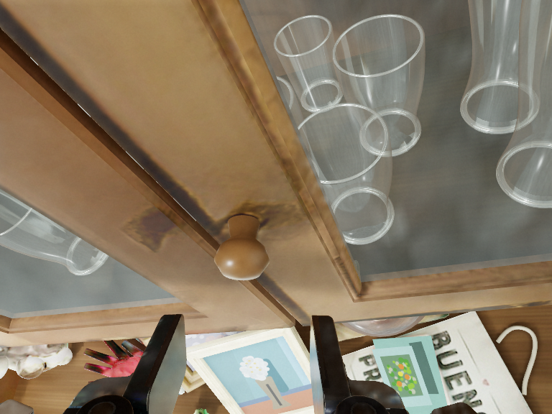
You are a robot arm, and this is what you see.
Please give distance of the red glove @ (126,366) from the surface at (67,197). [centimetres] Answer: 63 centimetres
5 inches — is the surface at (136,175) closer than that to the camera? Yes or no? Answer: No
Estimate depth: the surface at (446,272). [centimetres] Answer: 28 centimetres
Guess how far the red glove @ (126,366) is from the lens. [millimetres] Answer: 715 millimetres
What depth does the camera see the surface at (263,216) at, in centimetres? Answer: 19 centimetres
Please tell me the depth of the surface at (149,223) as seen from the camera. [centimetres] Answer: 20 centimetres
